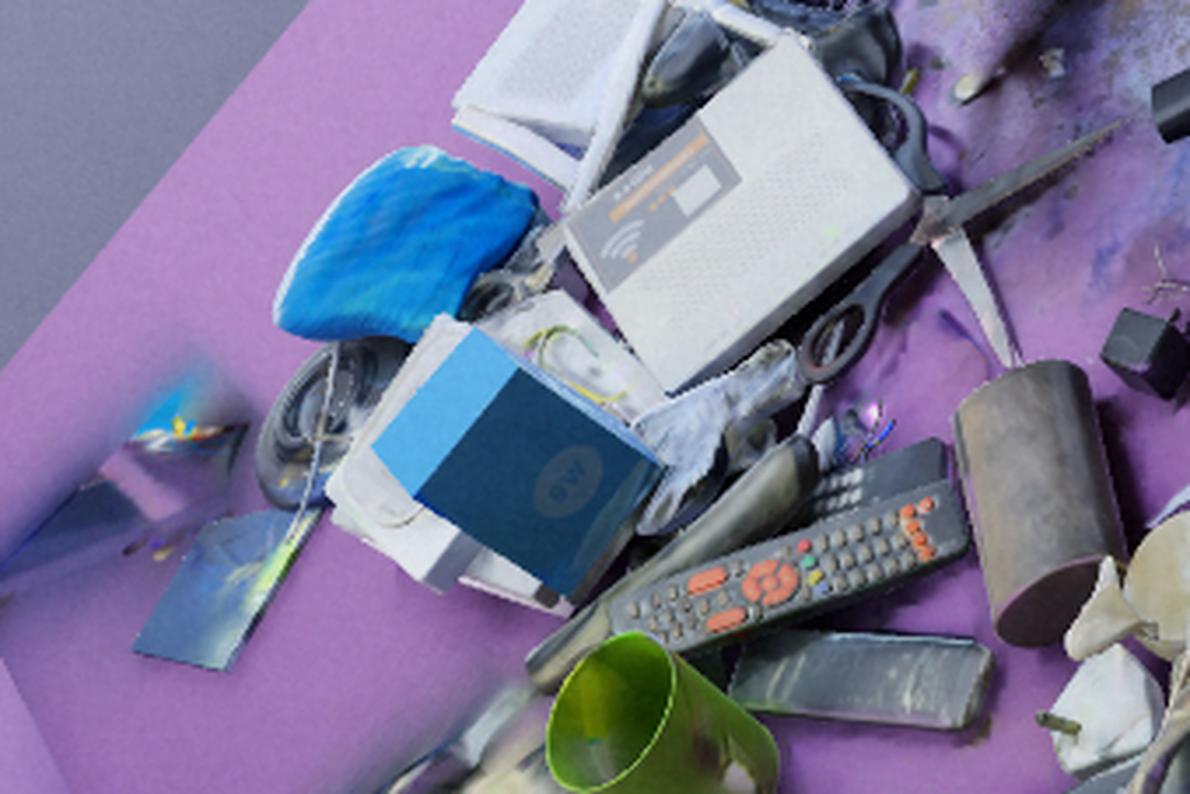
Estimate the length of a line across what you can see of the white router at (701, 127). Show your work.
Physical span ≈ 19.6 cm
Endpoints: (546, 259), (800, 45)
Apparent span = √((800 − 546)² + (259 − 45)²) = 332 px
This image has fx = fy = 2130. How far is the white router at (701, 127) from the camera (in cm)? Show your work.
Distance = focal length × physical span ÷ apparent span = 2130 × 19.6 ÷ 332 = 125.7 cm
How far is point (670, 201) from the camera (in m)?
1.191
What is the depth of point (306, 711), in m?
1.239
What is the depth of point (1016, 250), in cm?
111.2
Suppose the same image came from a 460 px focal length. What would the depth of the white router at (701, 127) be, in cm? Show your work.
Distance = focal length × physical span ÷ apparent span = 460 × 19.6 ÷ 332 = 27.2 cm
